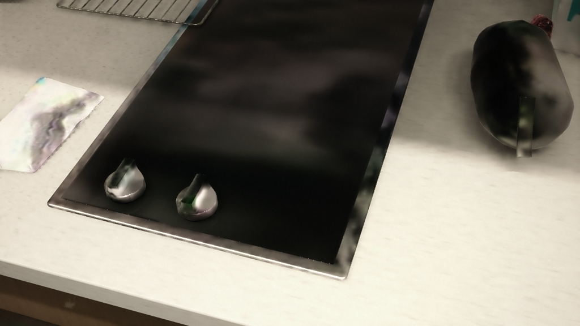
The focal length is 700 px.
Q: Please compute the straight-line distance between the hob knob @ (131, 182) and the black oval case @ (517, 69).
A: 39.8 centimetres.
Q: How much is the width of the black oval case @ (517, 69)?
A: 9.1 centimetres.
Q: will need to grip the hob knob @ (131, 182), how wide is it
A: 3.5 centimetres.
